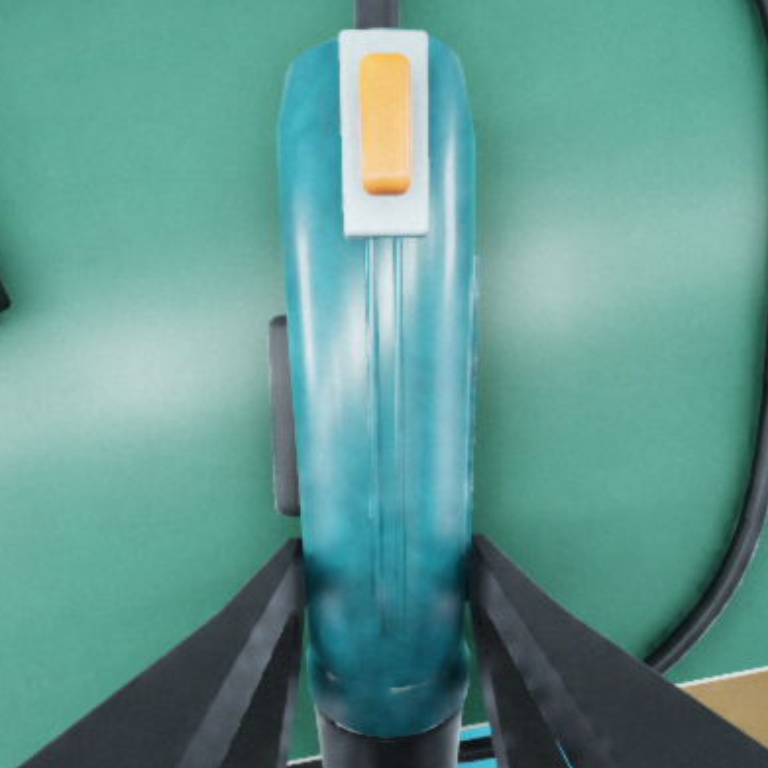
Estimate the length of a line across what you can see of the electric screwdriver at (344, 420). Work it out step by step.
Actual size ≈ 4.3 cm
Edge pixels: (271, 419), (472, 424)
Apparent size = sqrt((472 - 271)^2 + (424 - 419)^2) = 201 px
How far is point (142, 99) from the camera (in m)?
0.117
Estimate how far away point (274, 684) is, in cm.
9.1
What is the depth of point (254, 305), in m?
0.122
